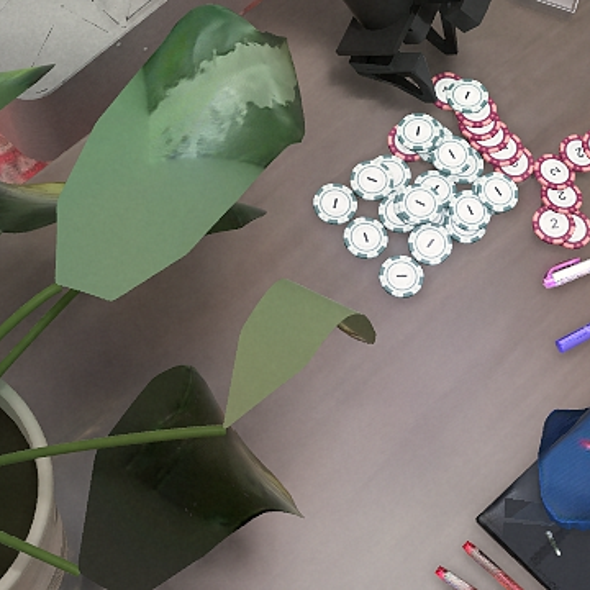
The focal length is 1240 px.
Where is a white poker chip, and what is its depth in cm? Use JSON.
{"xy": [422, 125], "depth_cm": 114.1}
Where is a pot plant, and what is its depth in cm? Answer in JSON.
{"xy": [190, 481], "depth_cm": 74.7}
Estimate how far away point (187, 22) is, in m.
0.744
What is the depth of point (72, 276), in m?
0.666
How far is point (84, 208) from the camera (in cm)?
68.2
